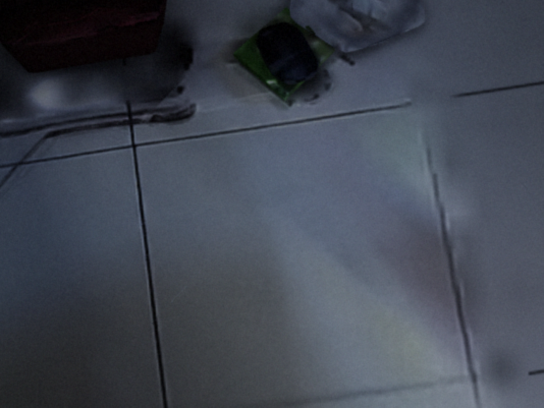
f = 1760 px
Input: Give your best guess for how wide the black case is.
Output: 0.2 feet
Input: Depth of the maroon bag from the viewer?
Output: 7.8 feet
